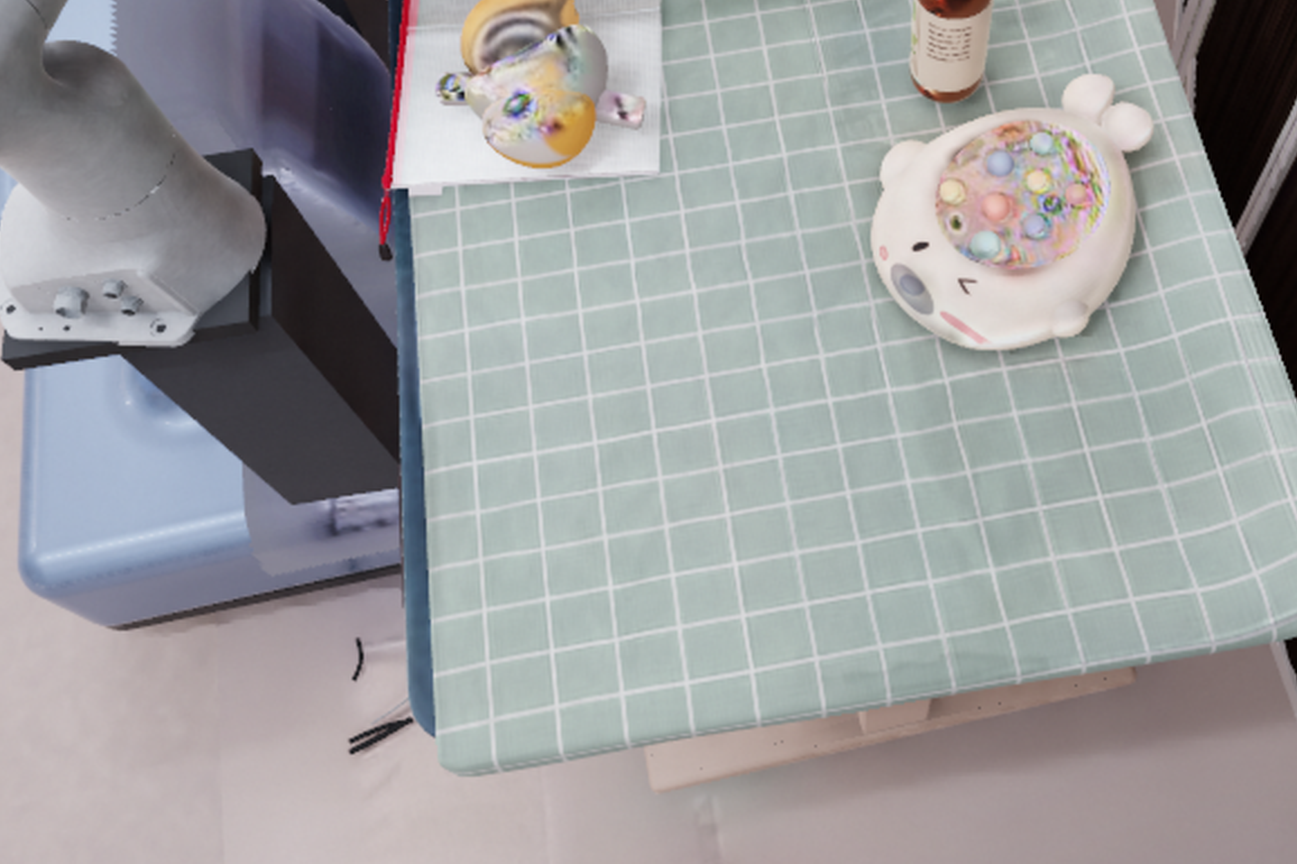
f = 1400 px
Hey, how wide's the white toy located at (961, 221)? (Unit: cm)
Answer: roughly 21.5cm
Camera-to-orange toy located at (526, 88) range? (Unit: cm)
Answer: roughly 115.5cm
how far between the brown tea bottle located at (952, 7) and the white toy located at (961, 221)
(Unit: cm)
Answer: roughly 16.9cm
